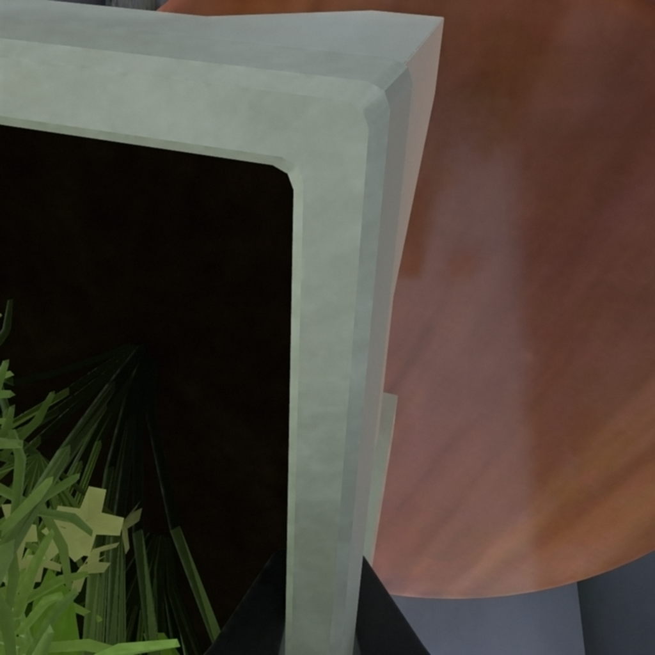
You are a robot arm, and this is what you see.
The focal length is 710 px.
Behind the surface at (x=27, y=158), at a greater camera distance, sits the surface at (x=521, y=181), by 12.7 cm.
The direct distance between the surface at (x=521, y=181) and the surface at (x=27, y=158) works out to 16.8 cm.
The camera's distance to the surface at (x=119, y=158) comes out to 9.9 cm.
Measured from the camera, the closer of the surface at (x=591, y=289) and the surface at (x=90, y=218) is the surface at (x=90, y=218).
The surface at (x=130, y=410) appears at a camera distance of 10.5 cm.
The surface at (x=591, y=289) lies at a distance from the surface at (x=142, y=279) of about 18.4 cm.
